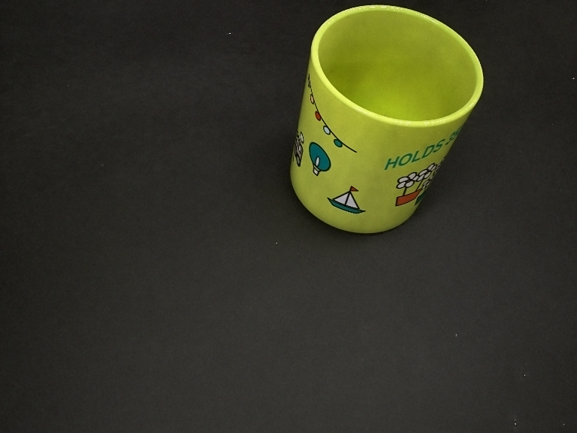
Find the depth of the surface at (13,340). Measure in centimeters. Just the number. 27.2
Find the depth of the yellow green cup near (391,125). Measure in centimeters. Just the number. 25.1
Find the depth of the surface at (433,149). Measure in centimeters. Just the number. 27.1
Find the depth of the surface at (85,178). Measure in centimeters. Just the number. 32.8
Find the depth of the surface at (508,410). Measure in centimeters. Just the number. 28.2
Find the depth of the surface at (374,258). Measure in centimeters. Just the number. 32.2
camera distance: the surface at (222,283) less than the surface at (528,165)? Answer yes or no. Yes.
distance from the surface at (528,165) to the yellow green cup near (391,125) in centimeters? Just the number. 17.0
